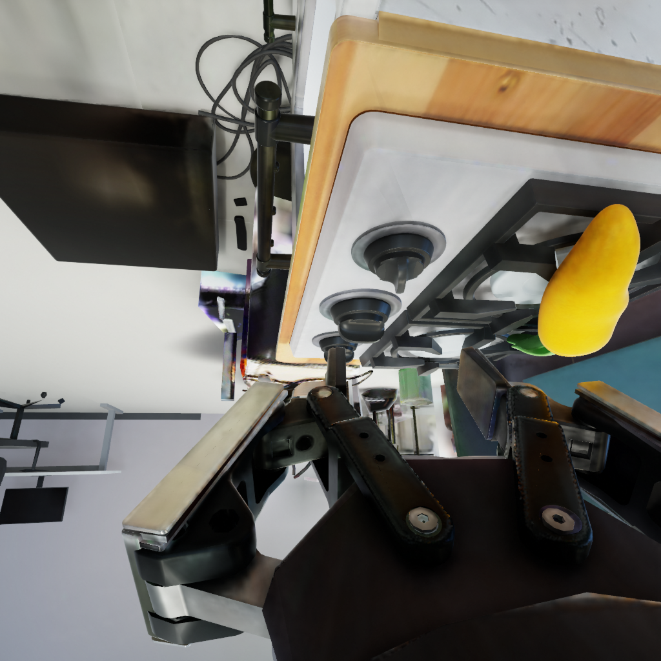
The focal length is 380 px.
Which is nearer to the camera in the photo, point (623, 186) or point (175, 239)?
point (623, 186)

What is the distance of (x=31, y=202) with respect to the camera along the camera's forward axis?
0.90m

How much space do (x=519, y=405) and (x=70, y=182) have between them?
1014mm

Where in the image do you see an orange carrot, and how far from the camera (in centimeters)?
(576, 322), 18.5 centimeters

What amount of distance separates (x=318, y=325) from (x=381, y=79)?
0.20m

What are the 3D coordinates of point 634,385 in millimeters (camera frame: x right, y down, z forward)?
(219, 40, 276)

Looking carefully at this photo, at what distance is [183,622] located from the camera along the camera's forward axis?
76 mm

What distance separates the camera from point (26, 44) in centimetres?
65.6

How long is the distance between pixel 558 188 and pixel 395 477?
14.3cm

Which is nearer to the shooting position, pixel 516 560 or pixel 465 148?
pixel 516 560

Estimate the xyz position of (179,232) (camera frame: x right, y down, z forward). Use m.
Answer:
(-0.404, -0.261, 1.023)

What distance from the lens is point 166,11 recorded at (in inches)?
24.18

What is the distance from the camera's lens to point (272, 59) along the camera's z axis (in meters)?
0.68

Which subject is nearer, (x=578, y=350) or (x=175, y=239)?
(x=578, y=350)

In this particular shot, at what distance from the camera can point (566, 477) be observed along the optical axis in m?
0.08

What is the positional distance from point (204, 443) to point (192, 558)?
0.090 ft

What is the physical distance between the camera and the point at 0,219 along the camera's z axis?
1.11 meters

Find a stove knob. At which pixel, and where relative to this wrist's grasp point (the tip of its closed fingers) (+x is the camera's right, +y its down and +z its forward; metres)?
[387, 254], offset (-0.003, -0.053, 0.021)

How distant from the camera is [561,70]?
0.13 m
